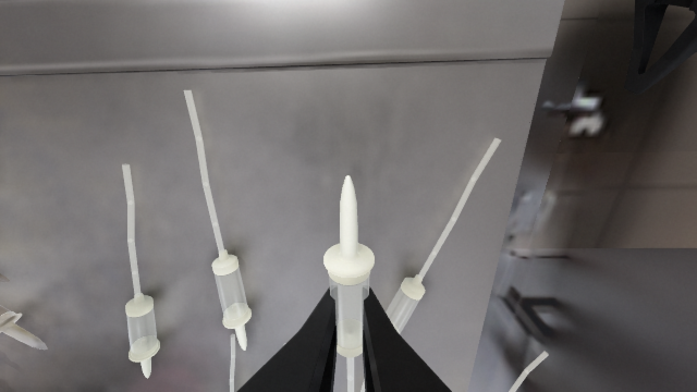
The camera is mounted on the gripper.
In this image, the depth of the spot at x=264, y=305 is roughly 171 mm.
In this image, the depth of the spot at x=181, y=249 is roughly 154 mm.
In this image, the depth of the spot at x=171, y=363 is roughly 197 mm.
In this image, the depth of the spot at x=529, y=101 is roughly 117 mm.
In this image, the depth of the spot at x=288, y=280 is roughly 162 mm.
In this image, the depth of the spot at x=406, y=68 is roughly 113 mm.
